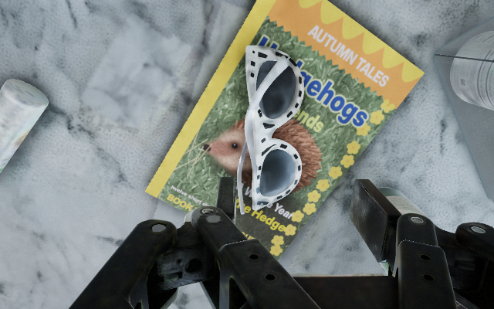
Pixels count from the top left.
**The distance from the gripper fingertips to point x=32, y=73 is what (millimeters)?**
210 millimeters

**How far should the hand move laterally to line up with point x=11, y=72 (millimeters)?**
left: 189 millimeters

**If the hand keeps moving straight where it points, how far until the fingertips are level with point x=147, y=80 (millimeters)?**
108 millimeters

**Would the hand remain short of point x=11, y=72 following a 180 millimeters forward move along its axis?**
no

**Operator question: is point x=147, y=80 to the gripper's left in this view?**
yes

